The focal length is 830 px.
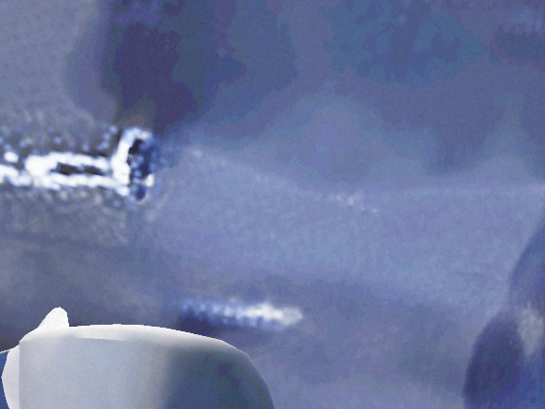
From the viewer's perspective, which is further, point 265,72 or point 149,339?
point 265,72

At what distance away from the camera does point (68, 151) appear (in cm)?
31.0

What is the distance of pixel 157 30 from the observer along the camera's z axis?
310 mm

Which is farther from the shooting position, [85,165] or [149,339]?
[85,165]

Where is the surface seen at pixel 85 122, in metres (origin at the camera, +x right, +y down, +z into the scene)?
(-0.071, -0.031, 0.310)

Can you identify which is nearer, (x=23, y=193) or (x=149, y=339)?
(x=149, y=339)

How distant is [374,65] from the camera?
31.5cm

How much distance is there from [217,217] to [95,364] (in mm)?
198

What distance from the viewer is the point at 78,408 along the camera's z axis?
118 mm

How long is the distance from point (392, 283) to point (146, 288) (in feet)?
0.308

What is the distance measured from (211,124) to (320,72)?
0.150ft

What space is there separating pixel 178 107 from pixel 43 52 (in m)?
0.056

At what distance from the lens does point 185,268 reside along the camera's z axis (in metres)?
0.315

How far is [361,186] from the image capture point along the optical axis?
12.46 inches

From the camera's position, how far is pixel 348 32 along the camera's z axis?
1.028 feet

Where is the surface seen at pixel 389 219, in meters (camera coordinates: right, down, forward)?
(0.045, 0.006, 0.318)

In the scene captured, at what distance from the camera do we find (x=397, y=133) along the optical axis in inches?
12.45

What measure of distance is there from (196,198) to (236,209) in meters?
0.016

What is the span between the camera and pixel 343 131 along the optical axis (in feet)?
1.034

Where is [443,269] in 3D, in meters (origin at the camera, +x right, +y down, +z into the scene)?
(0.064, 0.024, 0.313)

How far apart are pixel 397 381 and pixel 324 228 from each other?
0.066 m
